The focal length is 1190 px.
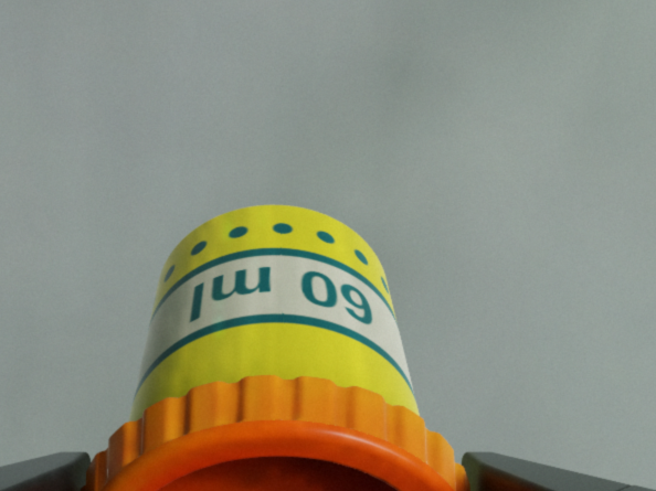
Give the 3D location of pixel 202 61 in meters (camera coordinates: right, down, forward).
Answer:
(-0.027, -0.040, 0.255)

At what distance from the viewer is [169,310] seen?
6.61 inches

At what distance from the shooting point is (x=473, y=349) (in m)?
0.307

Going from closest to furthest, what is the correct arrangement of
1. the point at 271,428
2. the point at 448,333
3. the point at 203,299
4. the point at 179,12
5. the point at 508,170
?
the point at 271,428, the point at 203,299, the point at 179,12, the point at 508,170, the point at 448,333

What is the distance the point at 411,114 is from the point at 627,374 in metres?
0.100

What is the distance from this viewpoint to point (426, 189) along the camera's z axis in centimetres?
27.7

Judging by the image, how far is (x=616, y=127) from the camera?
0.884ft

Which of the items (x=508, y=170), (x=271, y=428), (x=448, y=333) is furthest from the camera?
(x=448, y=333)

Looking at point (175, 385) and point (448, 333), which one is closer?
point (175, 385)

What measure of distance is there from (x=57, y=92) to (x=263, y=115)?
45mm

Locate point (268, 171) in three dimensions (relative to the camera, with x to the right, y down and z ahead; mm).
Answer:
(-14, -17, 272)

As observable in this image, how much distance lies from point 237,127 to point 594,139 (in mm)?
81

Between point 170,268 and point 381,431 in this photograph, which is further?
point 170,268

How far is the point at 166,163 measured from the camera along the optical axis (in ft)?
0.884

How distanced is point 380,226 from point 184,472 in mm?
152

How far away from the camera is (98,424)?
0.317 m

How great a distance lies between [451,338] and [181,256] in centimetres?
13.8

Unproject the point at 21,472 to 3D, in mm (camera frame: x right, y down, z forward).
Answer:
(-36, 27, 137)

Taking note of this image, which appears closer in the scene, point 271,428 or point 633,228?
point 271,428

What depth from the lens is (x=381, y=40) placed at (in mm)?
254

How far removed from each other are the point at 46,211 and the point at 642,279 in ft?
0.477

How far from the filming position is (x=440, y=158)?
272mm

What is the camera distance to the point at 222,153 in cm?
26.9
